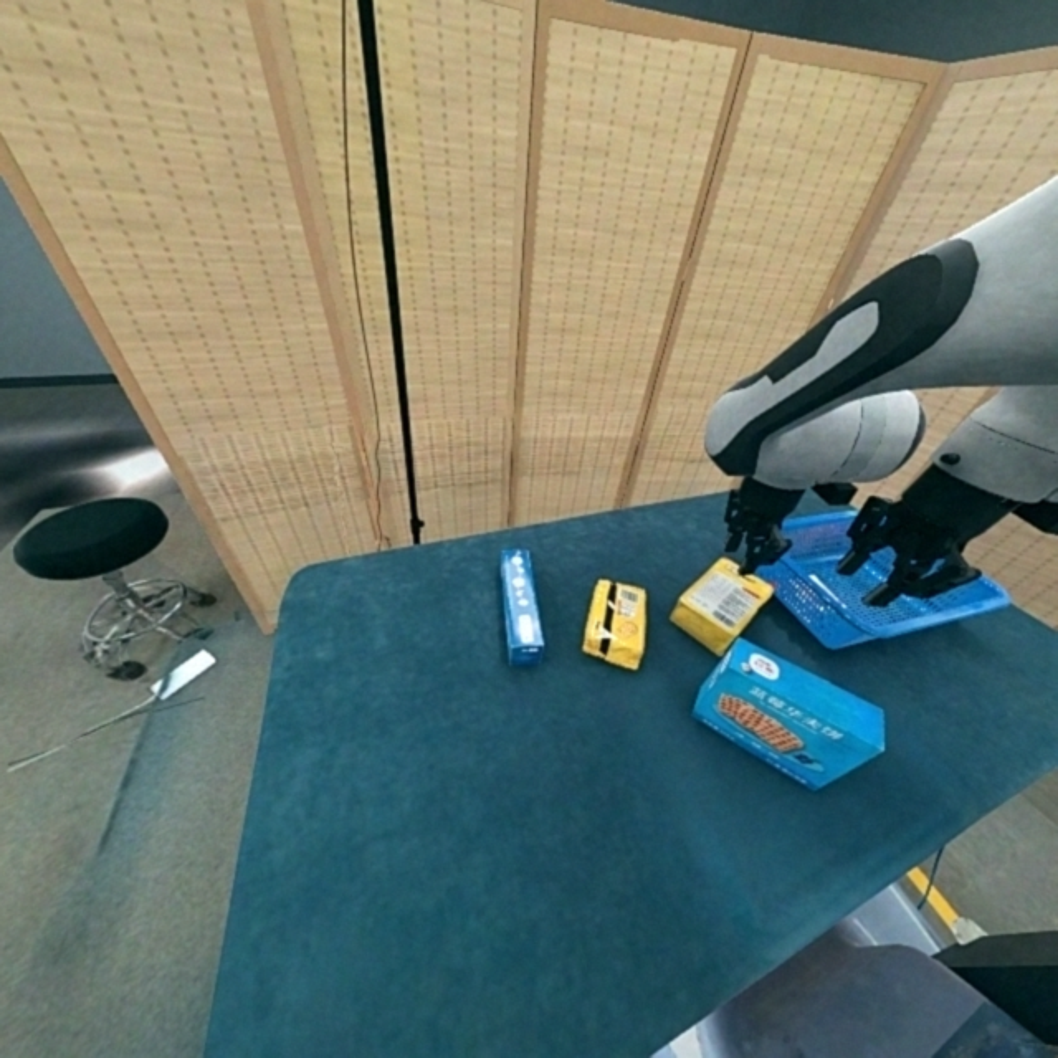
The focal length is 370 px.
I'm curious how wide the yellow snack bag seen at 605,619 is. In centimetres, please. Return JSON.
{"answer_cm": 9.2}
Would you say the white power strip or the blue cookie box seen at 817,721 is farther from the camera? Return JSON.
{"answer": "white power strip"}
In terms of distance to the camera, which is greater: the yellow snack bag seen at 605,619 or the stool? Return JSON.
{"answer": "stool"}
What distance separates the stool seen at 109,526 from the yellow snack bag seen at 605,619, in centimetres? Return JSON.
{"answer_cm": 151.1}
